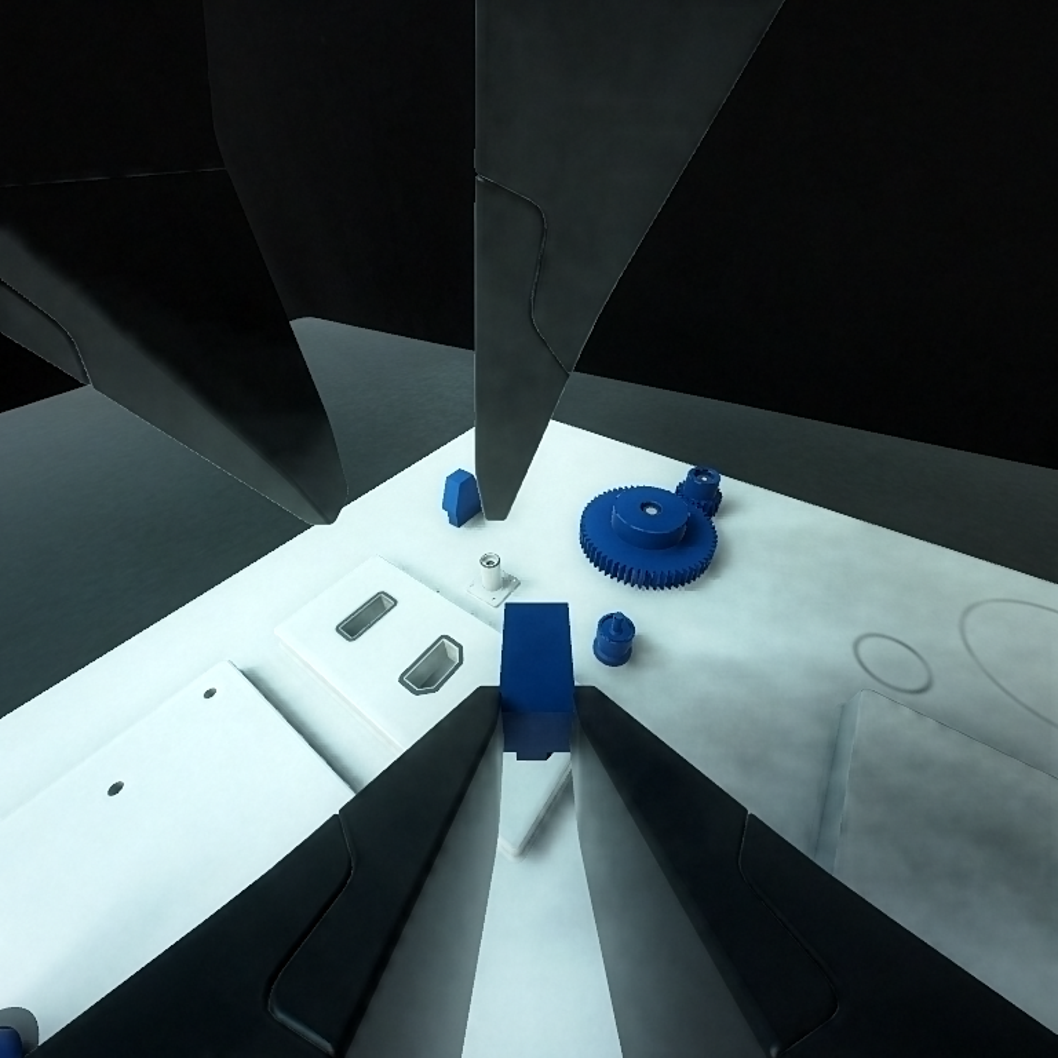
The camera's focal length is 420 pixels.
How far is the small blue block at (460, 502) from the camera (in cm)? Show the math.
Real span ≈ 2.6 cm
Endpoints: (454, 472), (465, 522)
Span in pixels = sqrt((465 - 454)^2 + (522 - 472)^2) = 51 px
Depth = focal length * real span / span in pixels = 420 * 2.6 / 51 = 21.4 cm
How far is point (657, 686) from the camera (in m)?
0.149
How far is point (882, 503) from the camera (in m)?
0.232
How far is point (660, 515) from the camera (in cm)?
18.6
